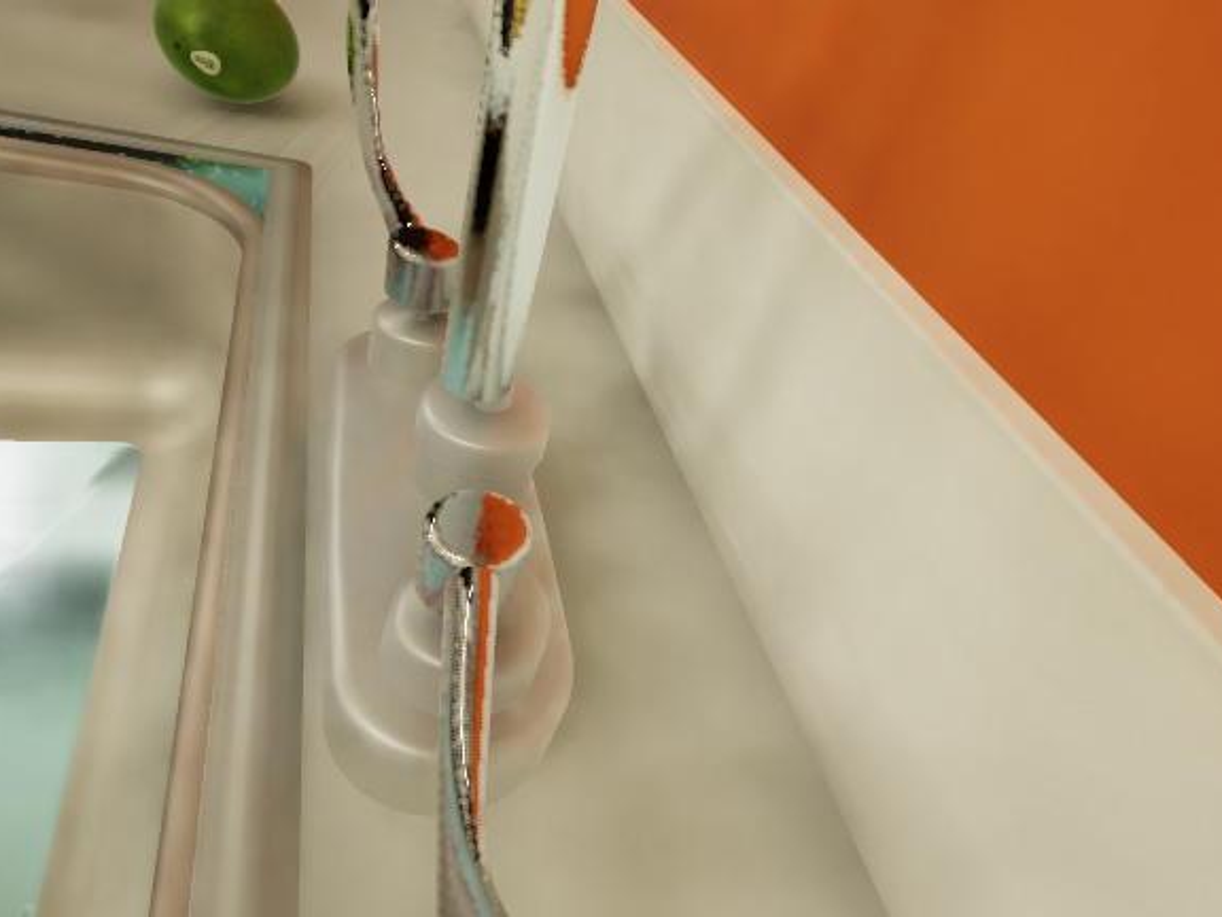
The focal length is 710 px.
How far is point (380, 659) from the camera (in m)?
0.145
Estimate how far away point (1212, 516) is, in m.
0.118
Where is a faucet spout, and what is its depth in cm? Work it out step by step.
Location: (537, 71)
Opposite edges: (467, 186), (553, 205)
Size in the image = sqrt((553 - 467)^2 + (205 - 186)^2) = 88 px
True size: about 1.6 cm
Distance = focal length * true size / size in the image = 710 * 1.6 / 88 = 12.9 cm
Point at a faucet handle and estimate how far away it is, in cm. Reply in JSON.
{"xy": [469, 576], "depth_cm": 11.8}
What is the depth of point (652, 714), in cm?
18.6
